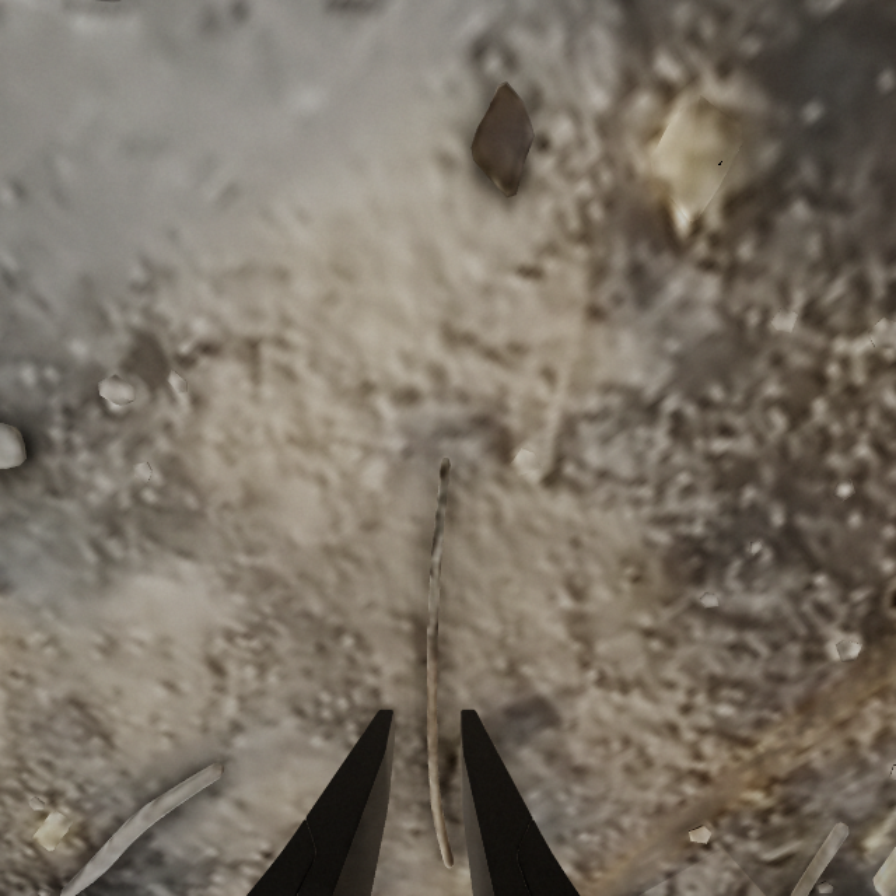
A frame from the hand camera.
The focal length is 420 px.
Estimate how much forward motion is left before the fingertips draw level with the dark bark flake located at 492,137. (in millimeters)
=> 11 mm.
Estimate how much forward motion is left before the fingertips draw level with point 139,794. (in millimeters)
=> 14 mm.
Estimate how much forward motion is left before the fingertips draw level with the long thin brown twig located at 444,479. (in millimeters)
=> 11 mm.
